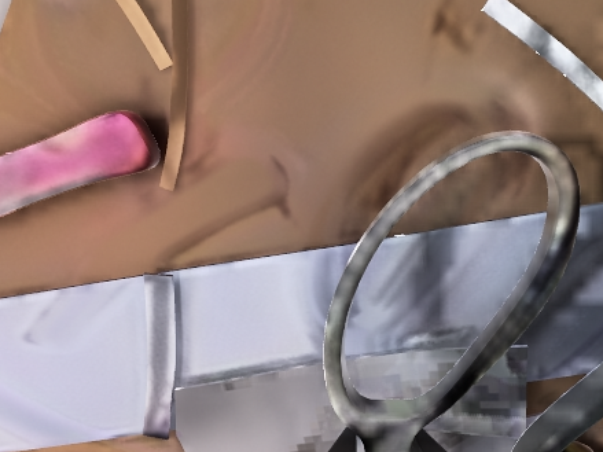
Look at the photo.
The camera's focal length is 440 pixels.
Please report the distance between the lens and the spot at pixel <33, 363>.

182 mm

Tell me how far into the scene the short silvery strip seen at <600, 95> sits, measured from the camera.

122 mm

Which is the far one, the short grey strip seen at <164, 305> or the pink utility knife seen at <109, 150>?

the short grey strip

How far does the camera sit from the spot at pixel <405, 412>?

121 mm

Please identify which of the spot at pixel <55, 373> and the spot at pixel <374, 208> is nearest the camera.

the spot at pixel <374, 208>

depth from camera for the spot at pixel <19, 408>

191 mm

